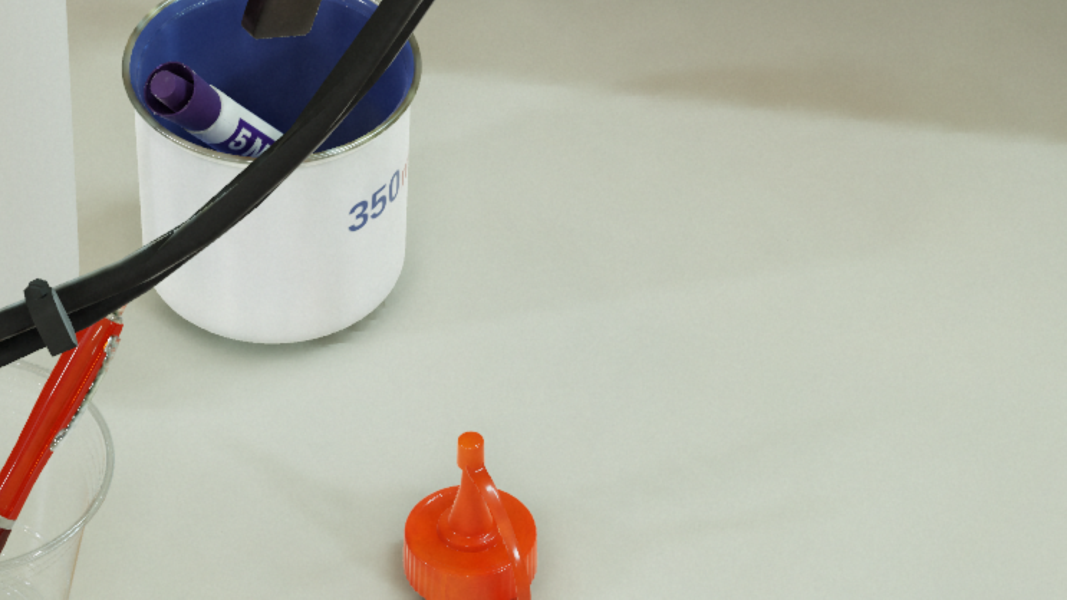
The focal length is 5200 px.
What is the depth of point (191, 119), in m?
1.663
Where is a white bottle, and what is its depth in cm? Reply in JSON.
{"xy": [13, 201], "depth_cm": 167.8}
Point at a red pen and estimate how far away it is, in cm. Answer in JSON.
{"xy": [73, 373], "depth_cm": 157.3}
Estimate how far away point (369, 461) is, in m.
1.672
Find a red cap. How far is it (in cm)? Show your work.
Pixel: (476, 563)
Edges: (409, 515), (531, 515)
Apparent span = 531 - 409 = 122 px
Real span ~ 3.8 cm
Distance = focal length * real span / apparent span = 5200 * 3.8 / 122 = 162.0 cm
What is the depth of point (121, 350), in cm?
171.1
